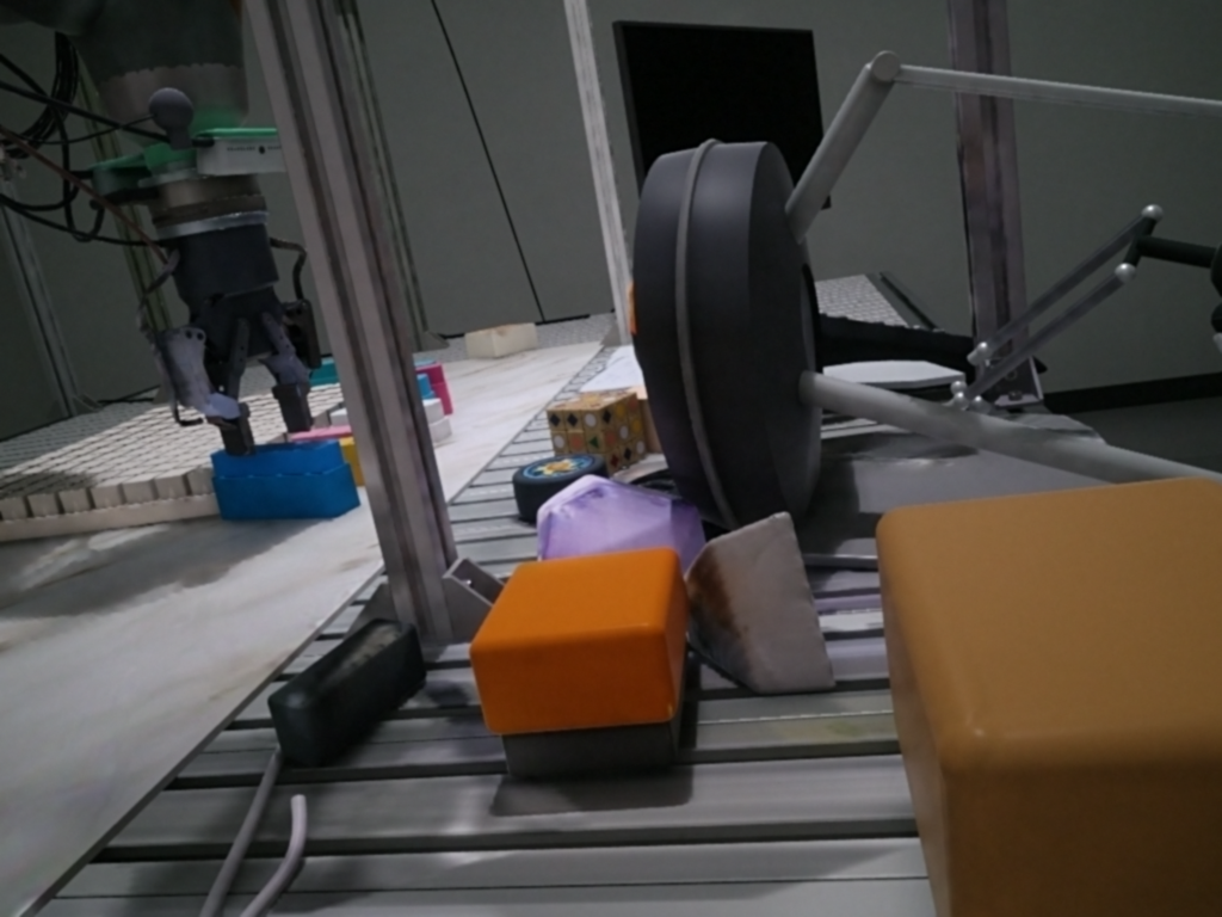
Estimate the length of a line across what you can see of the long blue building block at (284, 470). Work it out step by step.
Actual size ≈ 6.2 cm
Edge pixels: (283, 443), (287, 519)
Size in pixels = √((287 − 283)² + (519 − 443)²) = 76 px
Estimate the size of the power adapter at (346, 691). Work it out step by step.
Actual size ≈ 7.7 cm
Edge pixels: (279, 742), (418, 639)
Size in pixels = √((418 − 279)² + (742 − 639)²) = 173 px
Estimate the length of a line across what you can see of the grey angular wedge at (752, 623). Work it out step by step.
Actual size ≈ 6.8 cm
Edge pixels: (728, 533), (771, 693)
Size in pixels = √((771 − 728)² + (693 − 533)²) = 166 px
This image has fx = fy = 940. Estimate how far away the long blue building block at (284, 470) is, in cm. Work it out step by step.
Depth = focal length × actual size ÷ size in pixels = 940 × 6.2 ÷ 76 = 76.7 cm
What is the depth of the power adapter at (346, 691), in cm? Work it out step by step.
Depth = focal length × actual size ÷ size in pixels = 940 × 7.7 ÷ 173 = 41.8 cm
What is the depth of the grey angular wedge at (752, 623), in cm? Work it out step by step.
Depth = focal length × actual size ÷ size in pixels = 940 × 6.8 ÷ 166 = 38.5 cm
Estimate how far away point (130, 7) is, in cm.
62.6
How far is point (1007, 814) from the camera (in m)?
0.188
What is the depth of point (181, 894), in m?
0.330
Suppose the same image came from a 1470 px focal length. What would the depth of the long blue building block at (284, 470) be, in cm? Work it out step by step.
Depth = focal length × actual size ÷ size in pixels = 1470 × 6.2 ÷ 76 = 119.9 cm
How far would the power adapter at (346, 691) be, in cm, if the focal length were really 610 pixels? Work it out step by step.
Depth = focal length × actual size ÷ size in pixels = 610 × 7.7 ÷ 173 = 27.2 cm
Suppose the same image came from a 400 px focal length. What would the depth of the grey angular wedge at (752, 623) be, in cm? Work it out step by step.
Depth = focal length × actual size ÷ size in pixels = 400 × 6.8 ÷ 166 = 16.4 cm
